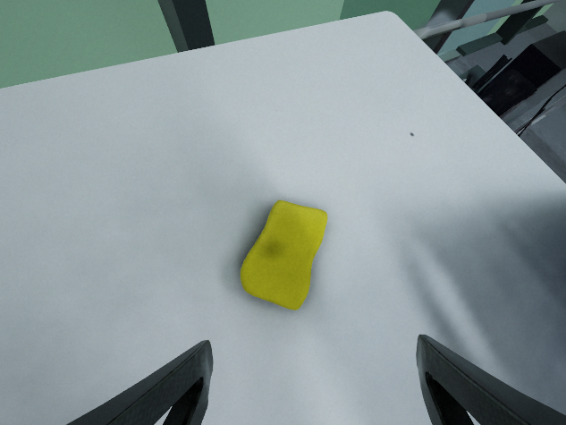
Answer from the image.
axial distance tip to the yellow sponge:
10.3 cm
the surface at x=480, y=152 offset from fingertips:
Right by 25.6 cm, up by 9.6 cm, forward by 25.3 cm
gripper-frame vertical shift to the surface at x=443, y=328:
Down by 8.8 cm
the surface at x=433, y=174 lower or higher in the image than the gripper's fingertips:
Higher
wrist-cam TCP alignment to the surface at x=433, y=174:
Right by 16.5 cm, up by 6.5 cm
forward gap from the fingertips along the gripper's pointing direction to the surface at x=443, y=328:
11.1 cm
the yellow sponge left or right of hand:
Left
